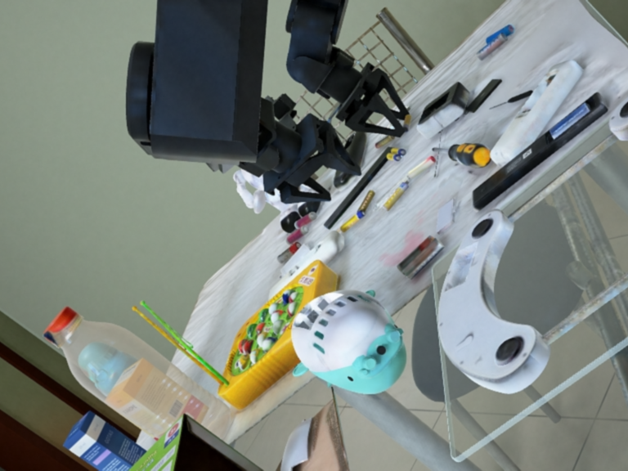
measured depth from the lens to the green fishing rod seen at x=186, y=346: 93.3 centimeters
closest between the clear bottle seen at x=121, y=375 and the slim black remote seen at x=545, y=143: The slim black remote
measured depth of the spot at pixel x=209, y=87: 61.3 centimeters
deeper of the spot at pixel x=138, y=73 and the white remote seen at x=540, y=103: The white remote seen at x=540, y=103
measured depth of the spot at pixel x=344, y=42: 286.6 centimeters
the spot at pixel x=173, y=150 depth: 64.0 centimeters
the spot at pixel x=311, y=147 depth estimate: 96.9 centimeters
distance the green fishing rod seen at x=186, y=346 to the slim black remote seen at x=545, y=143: 46.9 centimeters
